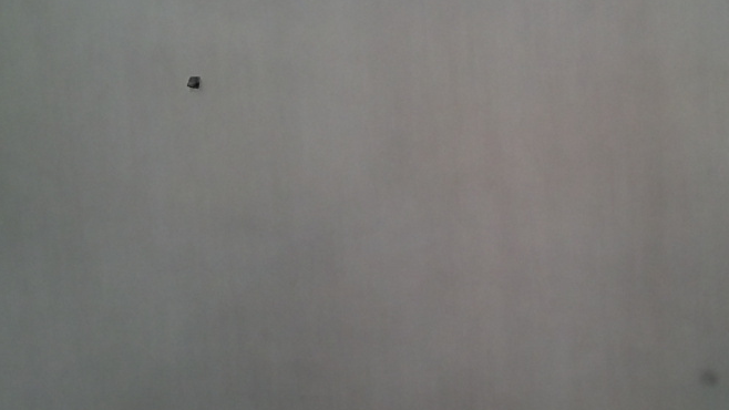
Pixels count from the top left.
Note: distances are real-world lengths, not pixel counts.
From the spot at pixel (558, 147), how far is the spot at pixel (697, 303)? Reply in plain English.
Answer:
About 3.5 centimeters, straight-line.
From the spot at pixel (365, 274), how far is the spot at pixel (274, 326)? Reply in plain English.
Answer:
About 1.7 centimeters, straight-line.
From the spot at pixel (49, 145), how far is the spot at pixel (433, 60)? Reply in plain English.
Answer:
About 6.3 centimeters, straight-line.
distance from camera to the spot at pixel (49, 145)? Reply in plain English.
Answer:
Looks like 10.1 centimeters.
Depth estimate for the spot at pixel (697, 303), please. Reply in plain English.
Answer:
The depth is 9.7 centimeters.
